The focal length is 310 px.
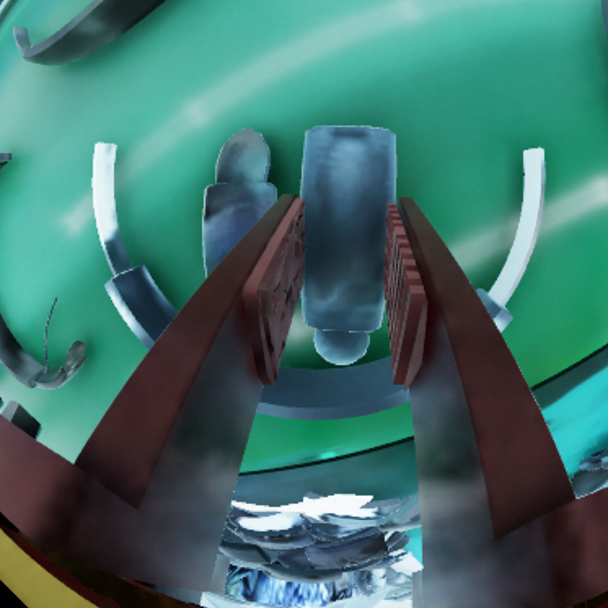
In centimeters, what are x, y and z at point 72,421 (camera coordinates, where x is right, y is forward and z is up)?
(-21.8, 21.9, -11.4)

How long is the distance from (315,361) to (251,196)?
3.08 inches

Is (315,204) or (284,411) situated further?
(284,411)

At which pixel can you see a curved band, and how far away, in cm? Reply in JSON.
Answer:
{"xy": [341, 325], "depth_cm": 8.8}

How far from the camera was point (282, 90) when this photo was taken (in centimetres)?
9.6

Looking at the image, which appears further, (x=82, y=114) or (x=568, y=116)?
(x=82, y=114)

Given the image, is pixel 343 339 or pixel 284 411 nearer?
pixel 343 339

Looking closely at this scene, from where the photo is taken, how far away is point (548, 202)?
3.68 inches

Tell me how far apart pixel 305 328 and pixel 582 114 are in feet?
0.523

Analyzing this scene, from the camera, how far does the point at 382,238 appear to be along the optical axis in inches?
2.94

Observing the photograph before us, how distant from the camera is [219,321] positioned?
36mm

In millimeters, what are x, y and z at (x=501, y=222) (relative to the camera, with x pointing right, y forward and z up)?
(78, 101, 31)

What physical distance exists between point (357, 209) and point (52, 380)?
0.722 ft

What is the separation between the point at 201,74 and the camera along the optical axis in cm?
9.7

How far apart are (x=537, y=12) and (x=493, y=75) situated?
1.88 inches

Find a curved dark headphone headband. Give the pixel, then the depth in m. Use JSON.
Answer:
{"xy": [114, 12], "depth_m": 0.071}

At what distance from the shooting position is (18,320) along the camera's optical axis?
183mm

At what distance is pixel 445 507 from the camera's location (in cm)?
2.5

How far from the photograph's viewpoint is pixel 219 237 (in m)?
0.104
